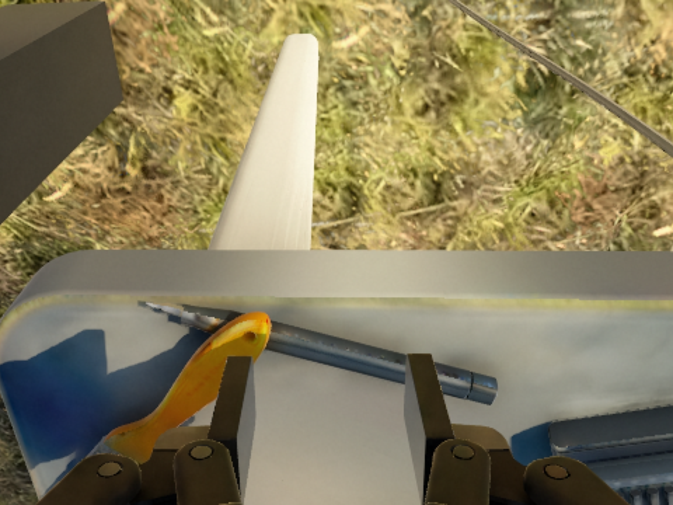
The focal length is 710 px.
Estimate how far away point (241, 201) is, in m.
0.494
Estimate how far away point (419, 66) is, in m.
0.937
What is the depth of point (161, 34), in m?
0.936
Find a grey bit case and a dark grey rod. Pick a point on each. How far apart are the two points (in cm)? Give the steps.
Grey bit case: pixel (597, 434), depth ≈ 28.9 cm
Dark grey rod: pixel (341, 357), depth ≈ 28.0 cm
Difference in the image plane ≈ 11.0 cm
Depth difference = 28.9 - 28.0 = 0.9 cm
Straight-line distance = √(difference in the image plane² + depth difference²) = √(11.0² + 0.9²) = 11.0 cm
